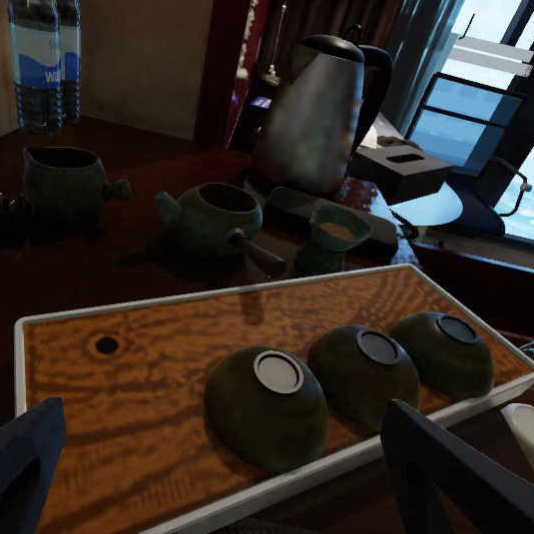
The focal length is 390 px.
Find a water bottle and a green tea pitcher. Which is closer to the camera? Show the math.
Water bottle: at (40, 6), depth ≈ 49.9 cm
Green tea pitcher: at (80, 183), depth ≈ 38.3 cm
Depths: 38.3 < 49.9
Closer to the camera: green tea pitcher
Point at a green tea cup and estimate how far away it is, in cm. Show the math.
Position in the image: (268, 411)
Edges: (216, 435), (319, 384)
Size in the image = √((319 - 216)² + (435 - 384)²) = 115 px
Real size ≈ 6.7 cm
Distance from the camera = focal length · real size / size in the image = 390 · 6.7 / 115 = 22.7 cm
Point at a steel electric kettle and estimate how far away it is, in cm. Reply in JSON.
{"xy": [287, 146], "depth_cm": 55.4}
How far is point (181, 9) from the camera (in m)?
0.611
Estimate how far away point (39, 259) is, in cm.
35.9
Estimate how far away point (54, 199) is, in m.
0.380
